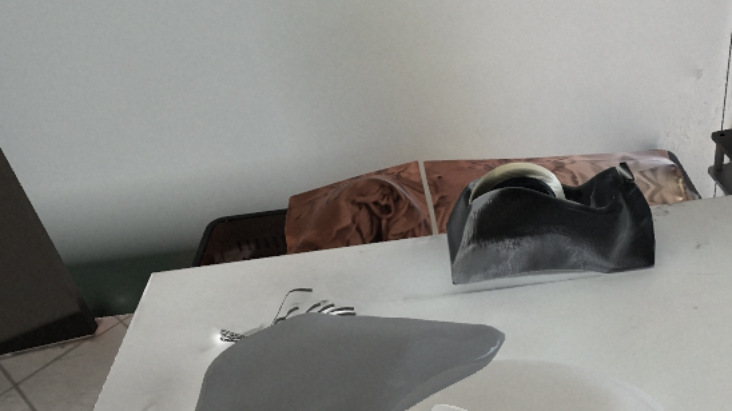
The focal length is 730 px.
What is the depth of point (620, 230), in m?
0.696
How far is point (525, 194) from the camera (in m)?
0.681
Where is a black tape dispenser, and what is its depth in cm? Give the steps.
Position in the image: (617, 240)
Endpoints: (447, 236), (651, 214)
Size in pixels = sqrt((651 - 447)^2 + (236 - 214)^2) = 205 px
Physical size ≈ 19.5 cm
Distance = focal length * physical size / size in pixels = 730 * 19.5 / 205 = 69.4 cm
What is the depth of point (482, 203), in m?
0.687
